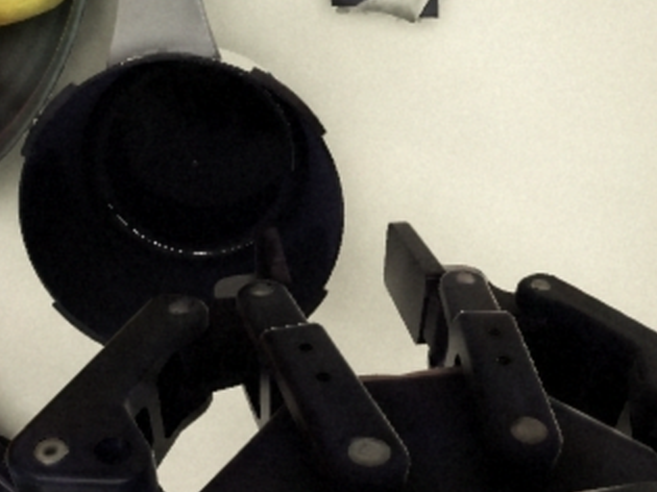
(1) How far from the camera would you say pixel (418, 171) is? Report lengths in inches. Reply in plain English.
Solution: The camera is 10.9 inches from pixel (418, 171).
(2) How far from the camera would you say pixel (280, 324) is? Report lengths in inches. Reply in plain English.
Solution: The camera is 4.4 inches from pixel (280, 324).
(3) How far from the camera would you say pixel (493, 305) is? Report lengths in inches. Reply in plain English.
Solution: The camera is 4.8 inches from pixel (493, 305).
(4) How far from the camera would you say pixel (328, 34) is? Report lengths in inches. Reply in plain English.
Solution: The camera is 9.5 inches from pixel (328, 34).
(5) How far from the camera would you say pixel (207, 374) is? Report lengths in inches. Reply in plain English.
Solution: The camera is 4.8 inches from pixel (207, 374).
